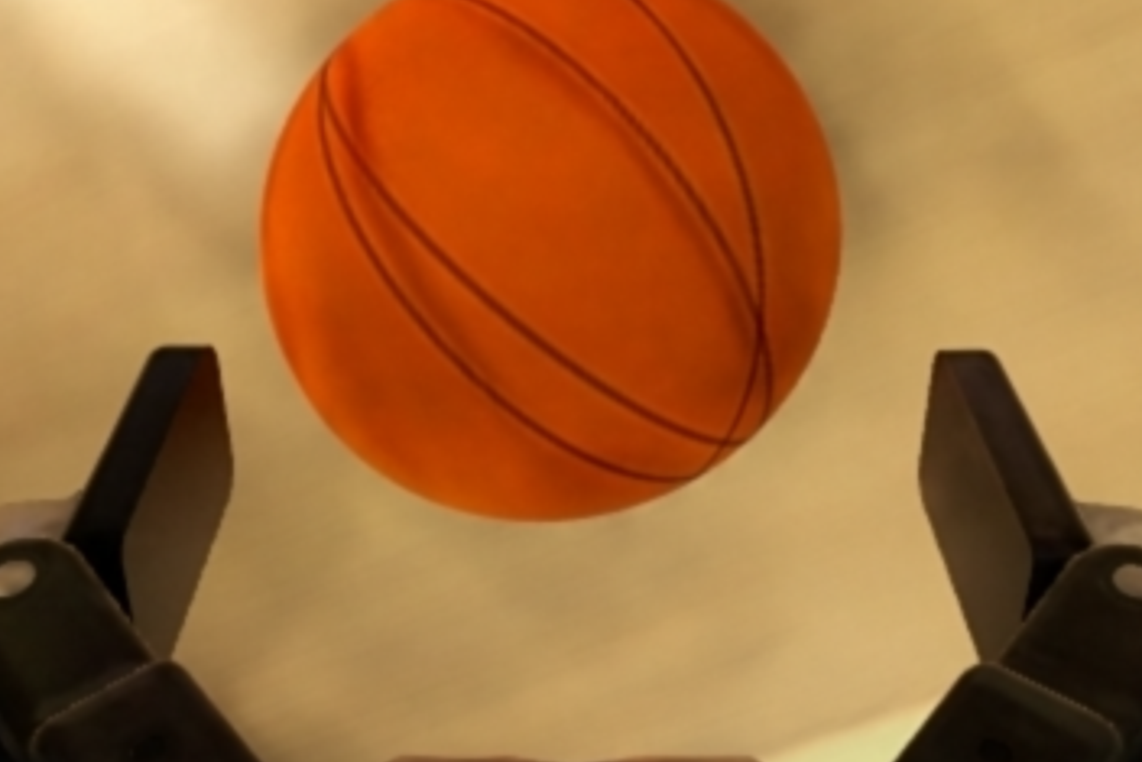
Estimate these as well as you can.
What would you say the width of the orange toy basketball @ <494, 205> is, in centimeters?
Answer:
8.2 centimeters
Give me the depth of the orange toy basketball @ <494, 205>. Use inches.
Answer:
6.6 inches
